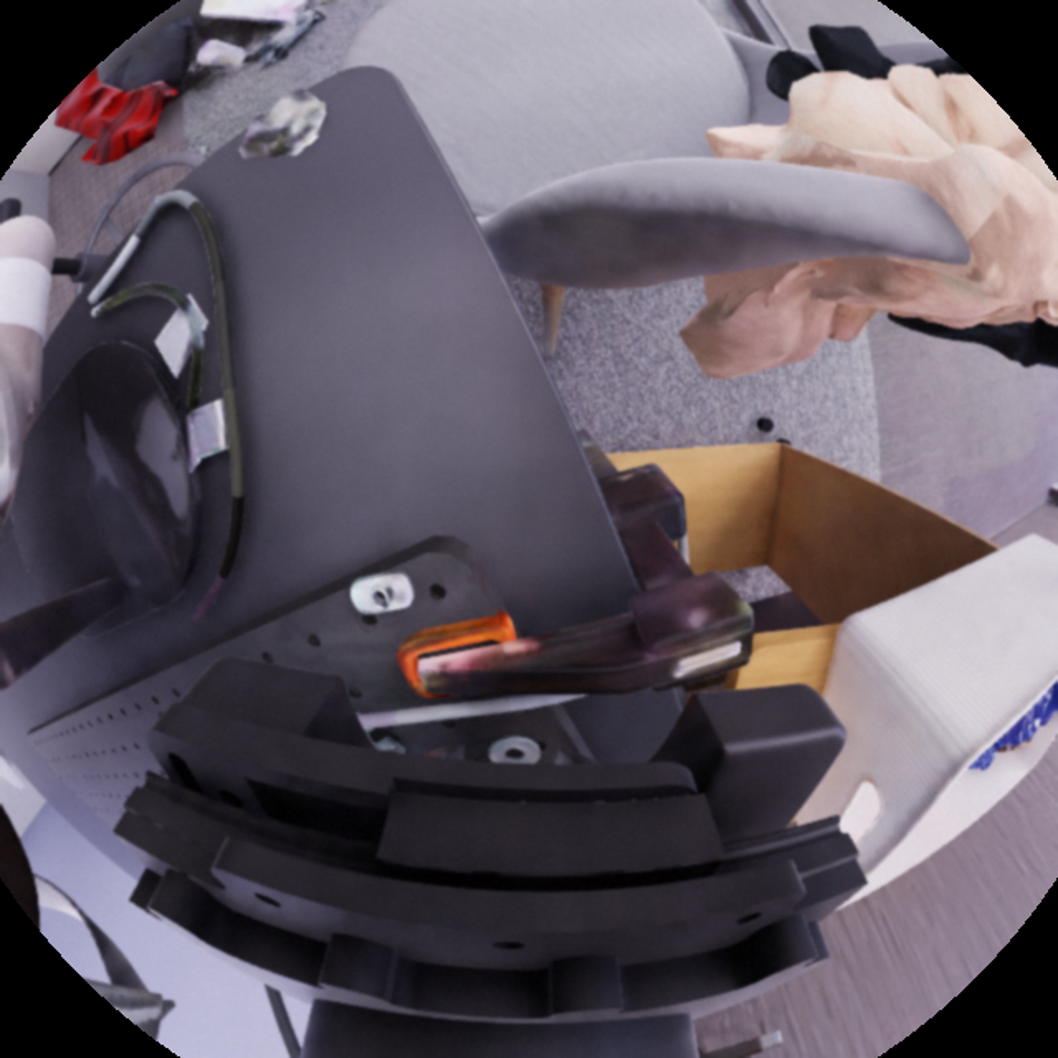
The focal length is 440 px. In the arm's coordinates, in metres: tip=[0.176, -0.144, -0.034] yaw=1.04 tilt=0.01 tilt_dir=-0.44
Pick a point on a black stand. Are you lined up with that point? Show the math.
Black stand: pixel (90, 518)
Where the gripper would land: (510, 745)
Offset right in the picture ≈ -0.188 m
Offset up in the picture ≈ 0.079 m
Picture right, in the arm's axes = (cos(yaw), sin(yaw)) = (cos(1.04), sin(1.04)) = (0.506, 0.862)
Picture up, in the arm's axes = (-sin(yaw), cos(yaw)) = (-0.862, 0.506)
Move = offset right × picture right + offset up × picture up = -0.188 × (0.506, 0.862) + 0.079 × (-0.862, 0.506) = (-0.163, -0.122) m
Goal = tip + move = (0.176, -0.144) + (-0.163, -0.122) = (0.013, -0.266) m
Distance to move = √((-0.163)² + (-0.122)²) = 0.204 m
Lined up (within 0.02 m)? 0.204 ≥ 0.02, so no
